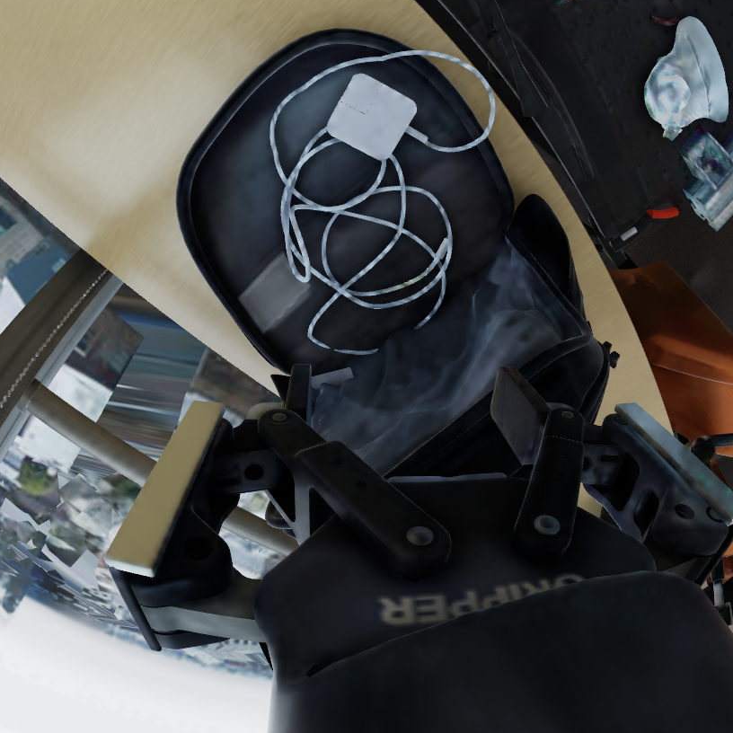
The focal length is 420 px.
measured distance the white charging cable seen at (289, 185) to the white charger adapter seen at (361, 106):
8.7cm
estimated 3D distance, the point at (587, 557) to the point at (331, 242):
32.6cm
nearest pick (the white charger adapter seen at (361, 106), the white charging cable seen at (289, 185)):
the white charger adapter
